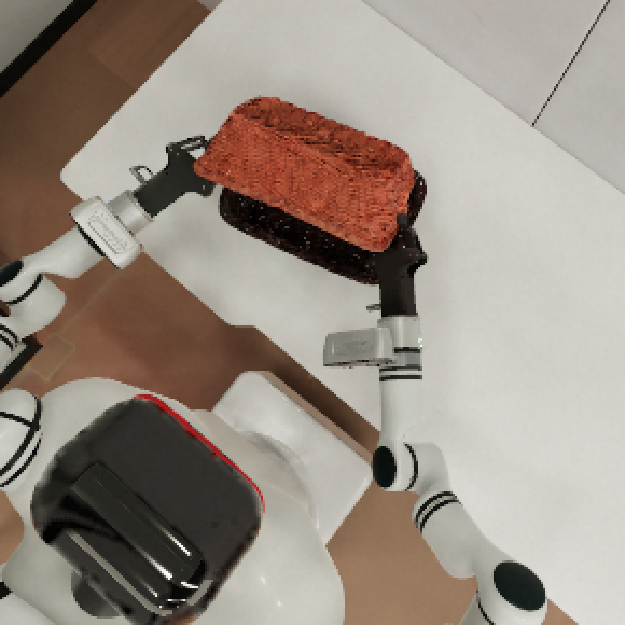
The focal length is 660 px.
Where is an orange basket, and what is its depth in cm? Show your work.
Position in the image: (235, 145)
Edge pixels: (220, 125), (406, 208)
Span in pixels = sqrt((406 - 220)**2 + (208 - 125)**2) = 204 px
Actual span ~ 29.2 cm
Depth = focal length * actual span / span in pixels = 660 * 29.2 / 204 = 94.5 cm
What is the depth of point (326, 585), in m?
0.60
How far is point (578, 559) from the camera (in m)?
1.02
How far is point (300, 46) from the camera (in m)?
1.21
